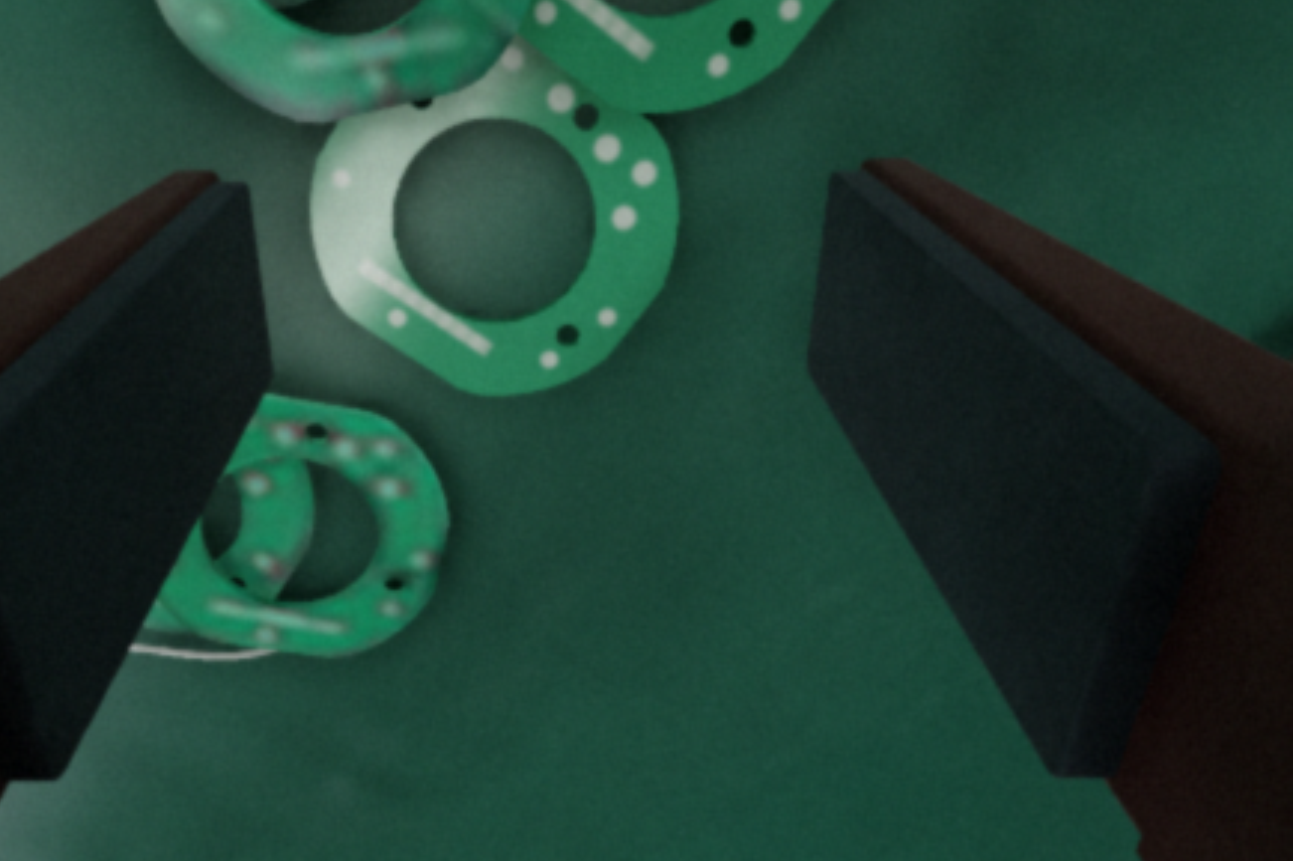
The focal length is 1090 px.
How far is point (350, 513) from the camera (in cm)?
15.4
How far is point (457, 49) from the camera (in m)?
0.117
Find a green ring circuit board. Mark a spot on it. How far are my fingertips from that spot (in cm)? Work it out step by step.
Where the fingertips would meet: at (537, 268), depth ≈ 10.8 cm
Green ring circuit board: at (364, 213), depth ≈ 13.1 cm
Forward = object depth − fingertip depth = 13.1 − 10.8 = 2.3 cm
Right of the fingertips ≈ -2.0 cm
Down from the fingertips ≈ -1.2 cm
Total distance = √(forward² + right² + down²) = √(2.3² + (-2.0)² + (-1.2)²) = 3.3 cm
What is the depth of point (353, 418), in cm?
14.2
